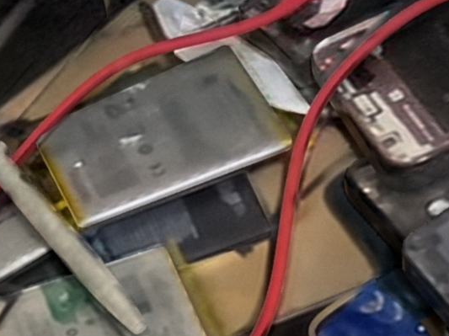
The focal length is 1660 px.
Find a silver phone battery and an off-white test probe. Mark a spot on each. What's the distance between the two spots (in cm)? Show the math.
Silver phone battery: at (213, 137), depth ≈ 63.6 cm
Off-white test probe: at (4, 173), depth ≈ 62.4 cm
Gap in the image plane ≈ 7.9 cm
Depth gap = 63.6 - 62.4 = 1.2 cm
Distance = √(gap in the image plane² + depth gap²) = √(7.9² + 1.2²) = 8.0 cm
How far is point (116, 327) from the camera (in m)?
0.584
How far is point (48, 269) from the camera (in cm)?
61.4
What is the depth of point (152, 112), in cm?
64.7
